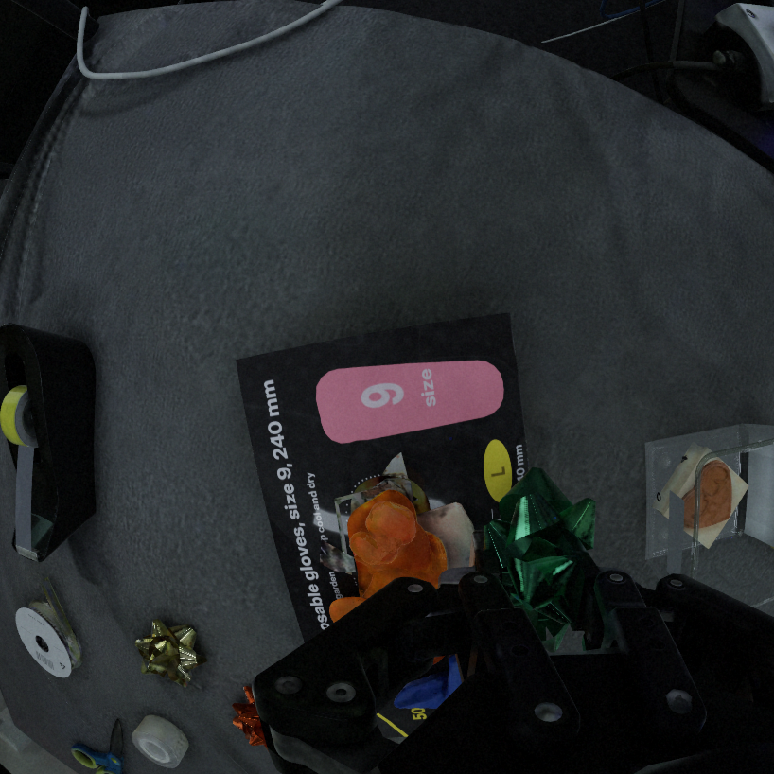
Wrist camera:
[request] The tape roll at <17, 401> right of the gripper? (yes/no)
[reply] No
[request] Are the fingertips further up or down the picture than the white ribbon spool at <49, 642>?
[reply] Up
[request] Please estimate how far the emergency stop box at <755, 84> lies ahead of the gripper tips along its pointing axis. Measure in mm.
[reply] 83
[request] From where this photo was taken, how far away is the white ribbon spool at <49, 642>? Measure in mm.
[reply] 280
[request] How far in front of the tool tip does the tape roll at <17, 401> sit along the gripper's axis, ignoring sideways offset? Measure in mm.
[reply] 26
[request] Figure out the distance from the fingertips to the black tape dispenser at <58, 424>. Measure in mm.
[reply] 285
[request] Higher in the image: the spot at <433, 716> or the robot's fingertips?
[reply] The robot's fingertips
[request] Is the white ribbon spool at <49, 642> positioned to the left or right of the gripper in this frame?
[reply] left
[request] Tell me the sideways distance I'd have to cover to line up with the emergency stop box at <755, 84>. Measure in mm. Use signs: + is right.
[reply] 205
